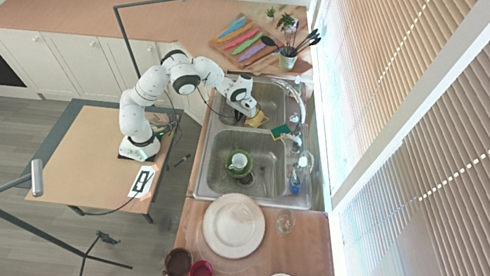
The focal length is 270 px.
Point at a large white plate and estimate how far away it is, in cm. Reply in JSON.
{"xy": [235, 222], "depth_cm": 118.6}
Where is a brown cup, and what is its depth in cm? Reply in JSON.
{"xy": [175, 268], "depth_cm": 106.2}
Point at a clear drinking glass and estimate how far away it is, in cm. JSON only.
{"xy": [287, 226], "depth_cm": 113.6}
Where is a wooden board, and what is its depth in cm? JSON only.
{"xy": [240, 19], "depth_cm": 212.7}
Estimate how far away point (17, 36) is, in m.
2.108
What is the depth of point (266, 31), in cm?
204.1
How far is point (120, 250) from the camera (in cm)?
190.6
